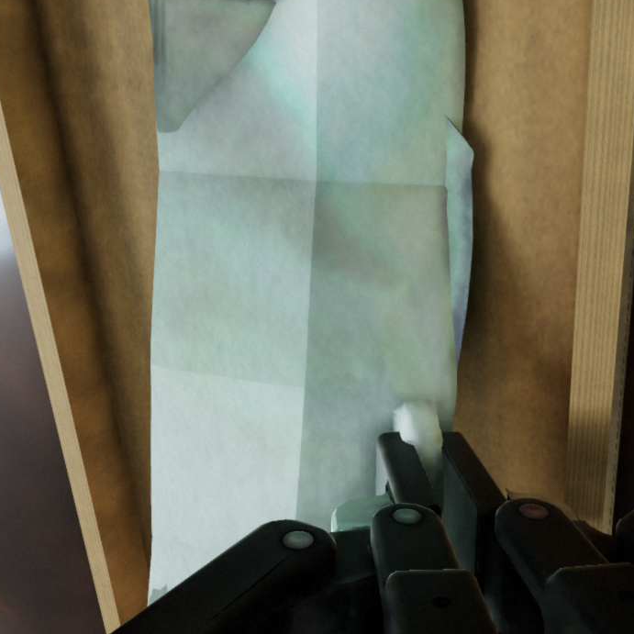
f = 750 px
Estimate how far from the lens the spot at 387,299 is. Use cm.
16.5 centimetres
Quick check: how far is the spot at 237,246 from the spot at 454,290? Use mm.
49 millimetres
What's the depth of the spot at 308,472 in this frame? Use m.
0.171 metres
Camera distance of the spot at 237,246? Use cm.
16.8 centimetres
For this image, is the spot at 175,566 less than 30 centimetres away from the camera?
yes
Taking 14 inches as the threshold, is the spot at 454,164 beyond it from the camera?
no
